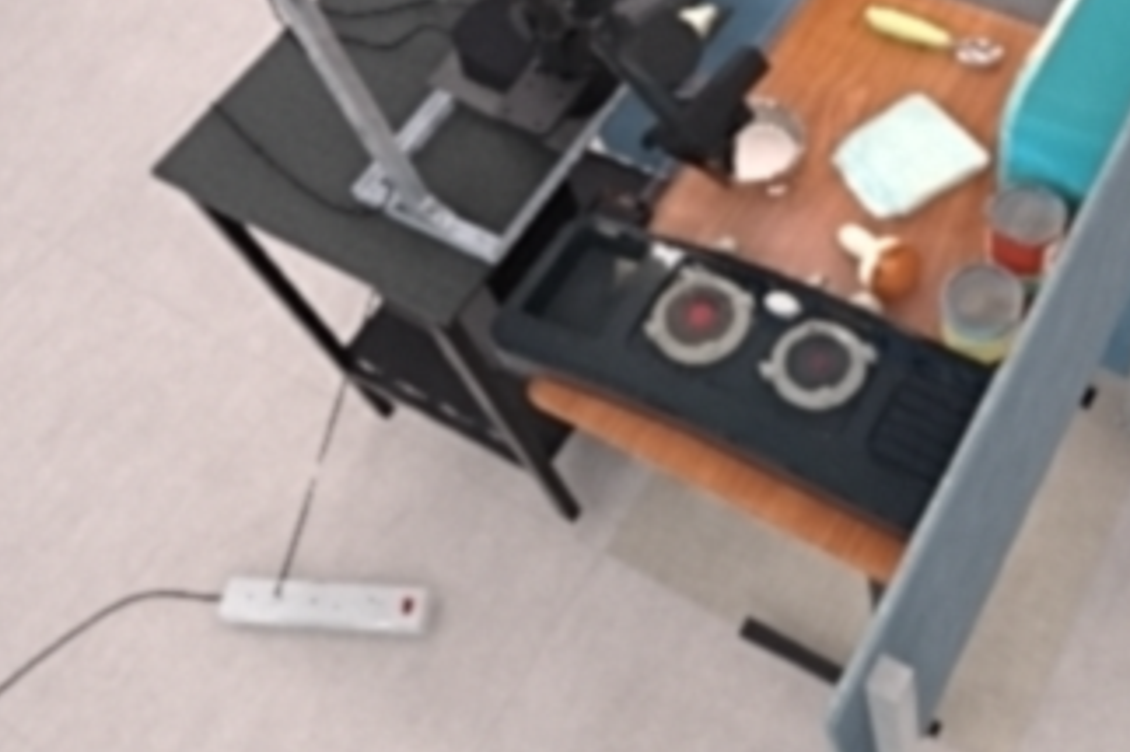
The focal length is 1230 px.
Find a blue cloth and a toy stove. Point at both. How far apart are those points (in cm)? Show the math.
Blue cloth: at (921, 155), depth ≈ 117.9 cm
Toy stove: at (879, 438), depth ≈ 98.5 cm
Difference across the image ≈ 24.5 cm
Depth difference = 117.9 - 98.5 = 19.4 cm
Total distance = √(difference across the image² + depth difference²) = √(24.5² + 19.4²) = 31.3 cm
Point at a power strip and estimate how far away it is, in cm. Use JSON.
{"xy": [337, 599], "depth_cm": 170.0}
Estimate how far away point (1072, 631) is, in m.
1.572
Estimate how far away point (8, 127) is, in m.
2.377
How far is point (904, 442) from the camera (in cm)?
98.0
